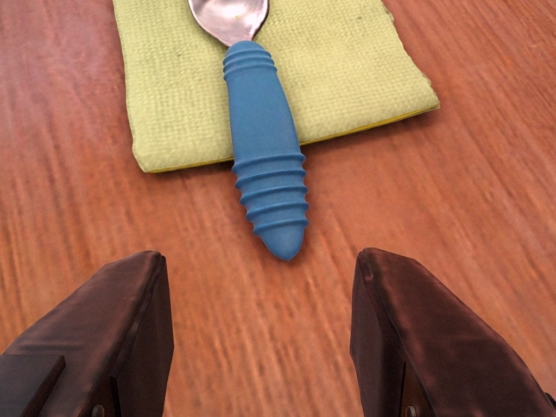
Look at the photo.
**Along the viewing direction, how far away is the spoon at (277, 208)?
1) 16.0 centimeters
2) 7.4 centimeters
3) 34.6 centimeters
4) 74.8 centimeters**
1) 16.0 centimeters

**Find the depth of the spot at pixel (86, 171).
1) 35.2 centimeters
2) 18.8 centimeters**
2) 18.8 centimeters

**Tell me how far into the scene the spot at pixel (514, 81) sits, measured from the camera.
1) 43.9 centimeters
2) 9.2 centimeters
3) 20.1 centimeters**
3) 20.1 centimeters

